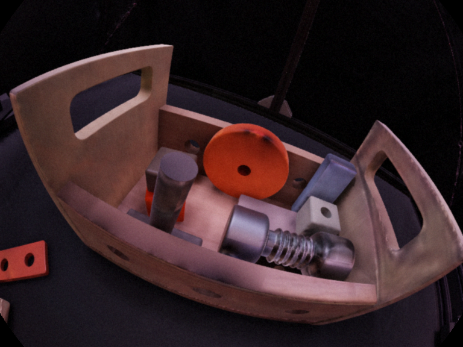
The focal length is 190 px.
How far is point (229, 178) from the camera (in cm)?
16.1
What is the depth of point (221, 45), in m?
0.34
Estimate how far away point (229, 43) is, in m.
0.33
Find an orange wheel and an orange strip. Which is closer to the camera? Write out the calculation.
Orange wheel: pixel (263, 168), depth ≈ 14.5 cm
Orange strip: pixel (37, 246), depth ≈ 8.6 cm
Compare the depths: 8.6 < 14.5
Closer: orange strip
